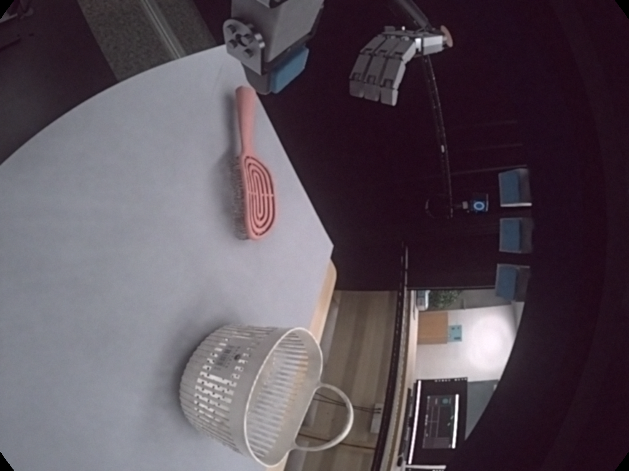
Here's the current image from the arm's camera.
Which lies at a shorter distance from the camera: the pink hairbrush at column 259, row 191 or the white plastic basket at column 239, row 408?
The white plastic basket

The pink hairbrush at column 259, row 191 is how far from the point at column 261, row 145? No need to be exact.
12 cm

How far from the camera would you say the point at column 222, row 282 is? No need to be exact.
31 cm

